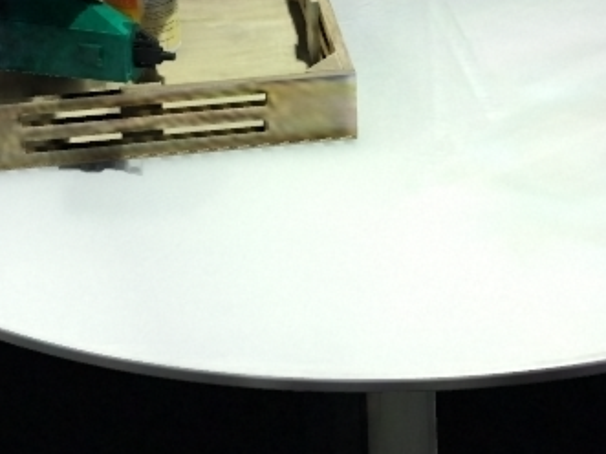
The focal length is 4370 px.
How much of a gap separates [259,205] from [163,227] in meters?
0.071

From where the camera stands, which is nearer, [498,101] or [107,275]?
[107,275]

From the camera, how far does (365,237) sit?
9.684 feet

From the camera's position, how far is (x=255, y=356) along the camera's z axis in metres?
2.806

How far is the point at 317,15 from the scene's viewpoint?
3.182 m

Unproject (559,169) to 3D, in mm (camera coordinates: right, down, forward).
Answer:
(178, -40, 3035)

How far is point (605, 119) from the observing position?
310.4cm

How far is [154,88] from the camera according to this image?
10.013ft

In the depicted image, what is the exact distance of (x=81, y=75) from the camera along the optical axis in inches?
119.24

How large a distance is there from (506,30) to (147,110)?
12.80 inches

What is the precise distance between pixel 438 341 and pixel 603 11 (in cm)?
53.1

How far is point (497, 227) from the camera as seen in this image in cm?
295.7

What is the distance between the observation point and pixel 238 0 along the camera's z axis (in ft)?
10.845

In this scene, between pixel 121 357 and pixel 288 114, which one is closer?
pixel 121 357

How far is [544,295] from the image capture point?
2.867m

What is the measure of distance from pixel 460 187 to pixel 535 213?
6.5 cm

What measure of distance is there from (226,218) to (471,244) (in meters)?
0.173

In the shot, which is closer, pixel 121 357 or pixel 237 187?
pixel 121 357

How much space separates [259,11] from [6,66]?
0.984 feet

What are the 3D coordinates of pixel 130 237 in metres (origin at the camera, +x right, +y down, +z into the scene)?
(-0.117, 0.007, 2.963)

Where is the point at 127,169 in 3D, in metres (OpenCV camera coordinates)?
(-0.123, -0.040, 3.057)
